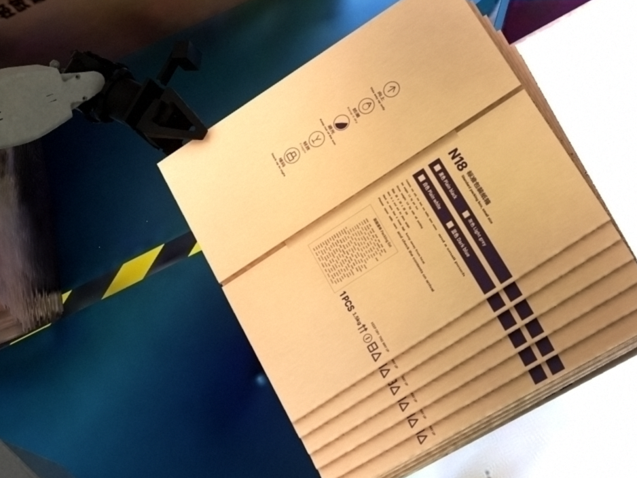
Looking through the camera, the flat brown carton seen at (x=362, y=293) is about 2.05 metres away.
From the lens, the spot at (x=413, y=400) is about 2.00 metres away.
In this image, the depth of the spot at (x=263, y=97) is roughly 2.18 metres.
The spot at (x=28, y=205) lies at roughly 2.81 metres from the camera.
From the look of it, the spot at (x=386, y=26) is 2.15 metres from the camera.
From where the picture was taken, the spot at (x=223, y=6) is about 2.87 metres away.
The segment joining the spot at (x=263, y=97) and the spot at (x=28, y=205) has a length of 0.75 metres.
The distance from the spot at (x=386, y=26) to the flat brown carton seen at (x=362, y=293) is 0.35 metres.
